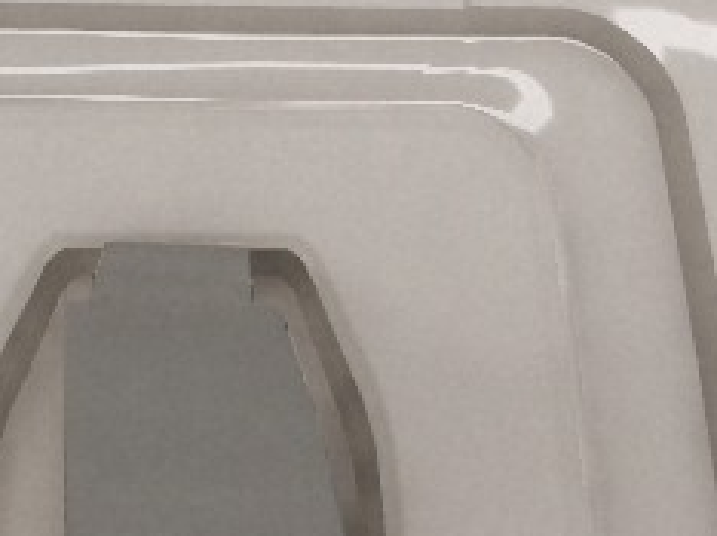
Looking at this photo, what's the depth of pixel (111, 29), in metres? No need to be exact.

0.13

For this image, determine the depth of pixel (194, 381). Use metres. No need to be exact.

0.10

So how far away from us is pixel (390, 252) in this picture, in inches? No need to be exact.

5

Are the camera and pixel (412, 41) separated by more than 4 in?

yep

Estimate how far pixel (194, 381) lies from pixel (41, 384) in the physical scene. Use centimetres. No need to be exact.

4

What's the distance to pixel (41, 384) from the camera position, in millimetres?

127

